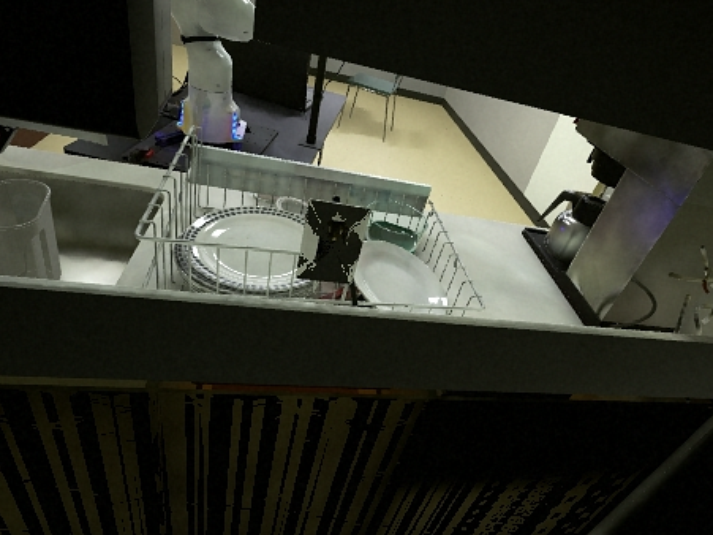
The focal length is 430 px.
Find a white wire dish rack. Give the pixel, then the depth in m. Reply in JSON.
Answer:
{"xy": [261, 168], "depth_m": 0.999}

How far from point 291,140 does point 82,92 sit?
1185 millimetres

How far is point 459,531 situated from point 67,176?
1.266 m

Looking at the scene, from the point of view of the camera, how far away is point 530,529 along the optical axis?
1164 millimetres

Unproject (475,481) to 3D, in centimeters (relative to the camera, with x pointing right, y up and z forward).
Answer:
(27.0, -48.0, 96.3)

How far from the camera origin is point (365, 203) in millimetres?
1097

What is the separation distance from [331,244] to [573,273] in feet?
2.403

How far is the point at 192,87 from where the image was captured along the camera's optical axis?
3.980ft

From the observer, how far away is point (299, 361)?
2.149ft

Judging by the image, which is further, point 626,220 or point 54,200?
point 54,200

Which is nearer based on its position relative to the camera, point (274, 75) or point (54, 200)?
point (54, 200)

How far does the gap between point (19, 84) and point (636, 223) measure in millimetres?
972

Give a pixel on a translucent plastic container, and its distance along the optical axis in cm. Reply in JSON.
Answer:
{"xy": [13, 249], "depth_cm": 79.4}

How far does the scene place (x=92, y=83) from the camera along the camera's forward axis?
416 millimetres

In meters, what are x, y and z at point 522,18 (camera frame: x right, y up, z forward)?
(0.163, 0.243, 0.400)

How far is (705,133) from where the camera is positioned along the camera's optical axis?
19.13 inches

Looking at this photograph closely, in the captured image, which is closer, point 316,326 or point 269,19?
point 269,19

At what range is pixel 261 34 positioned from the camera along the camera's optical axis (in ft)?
1.309

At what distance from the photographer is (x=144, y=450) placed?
766mm
